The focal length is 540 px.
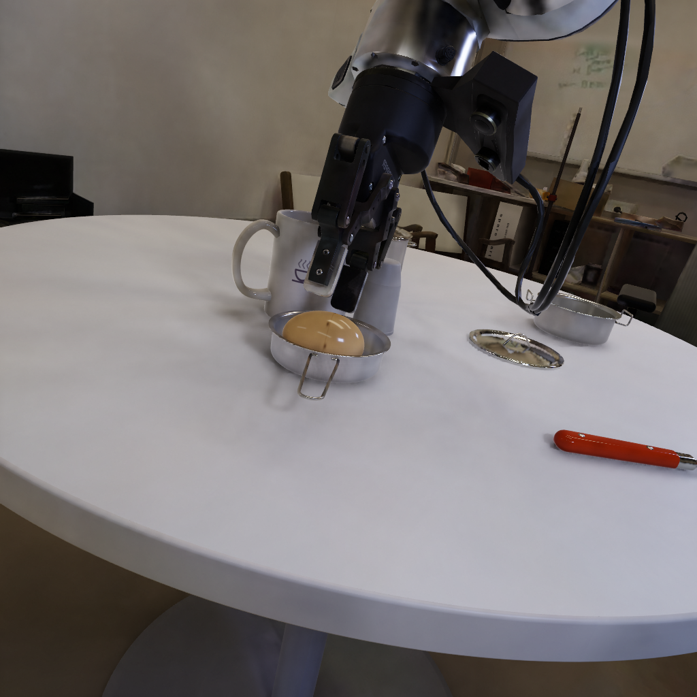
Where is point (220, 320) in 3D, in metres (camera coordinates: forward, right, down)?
(0.483, -0.114, -0.025)

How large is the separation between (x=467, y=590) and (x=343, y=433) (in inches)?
5.09

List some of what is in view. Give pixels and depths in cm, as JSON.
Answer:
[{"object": "open silver pot", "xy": [582, 312], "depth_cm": 70.9}, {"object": "fork", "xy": [630, 455], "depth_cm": 37.0}, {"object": "small silver pan", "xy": [343, 371], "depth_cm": 39.8}, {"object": "silver lid", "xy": [493, 342], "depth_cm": 57.2}]

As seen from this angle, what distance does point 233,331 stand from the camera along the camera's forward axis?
1.523ft

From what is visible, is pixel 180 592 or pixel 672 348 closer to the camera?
pixel 672 348

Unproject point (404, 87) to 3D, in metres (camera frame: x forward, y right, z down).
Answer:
(0.381, 0.040, -0.185)

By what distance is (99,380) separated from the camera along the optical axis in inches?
13.48

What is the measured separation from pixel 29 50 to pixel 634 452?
4.891 feet

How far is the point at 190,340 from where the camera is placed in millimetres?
429

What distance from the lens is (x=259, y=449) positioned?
0.996 feet

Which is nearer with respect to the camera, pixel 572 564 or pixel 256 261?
pixel 572 564

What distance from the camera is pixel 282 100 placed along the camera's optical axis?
1.937m

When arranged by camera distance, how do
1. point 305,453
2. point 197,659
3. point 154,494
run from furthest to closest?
point 197,659 > point 305,453 > point 154,494

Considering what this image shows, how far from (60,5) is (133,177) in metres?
0.437

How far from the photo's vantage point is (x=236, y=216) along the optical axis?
195.7 centimetres

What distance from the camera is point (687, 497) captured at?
0.346 metres

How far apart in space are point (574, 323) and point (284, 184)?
152.2cm

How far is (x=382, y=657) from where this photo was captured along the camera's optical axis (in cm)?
101.9
